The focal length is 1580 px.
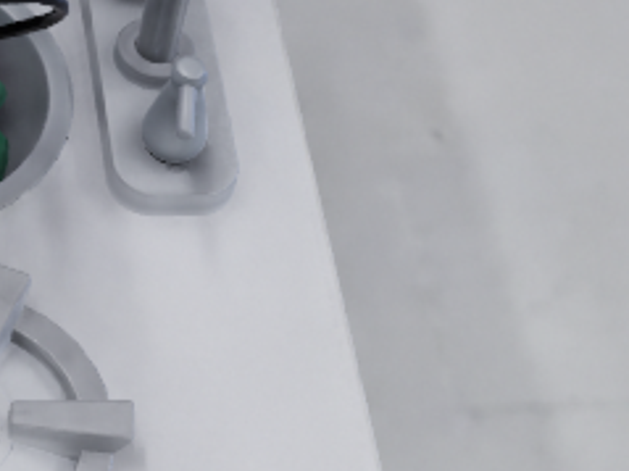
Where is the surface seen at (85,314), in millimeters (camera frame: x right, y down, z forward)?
(-97, 33, 664)

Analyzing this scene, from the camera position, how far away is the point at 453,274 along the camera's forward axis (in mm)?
1281

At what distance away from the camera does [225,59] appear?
2.521 ft

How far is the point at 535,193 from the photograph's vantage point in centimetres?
135.4

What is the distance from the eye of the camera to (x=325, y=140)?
1331mm

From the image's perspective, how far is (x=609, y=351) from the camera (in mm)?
1274

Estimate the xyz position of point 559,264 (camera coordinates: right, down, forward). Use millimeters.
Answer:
(204, 24, 1315)

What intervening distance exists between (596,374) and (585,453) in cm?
7.5

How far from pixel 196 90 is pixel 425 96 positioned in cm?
73.6

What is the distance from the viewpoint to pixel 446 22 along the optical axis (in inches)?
57.01

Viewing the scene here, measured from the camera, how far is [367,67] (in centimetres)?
139.2

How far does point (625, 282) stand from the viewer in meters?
1.320
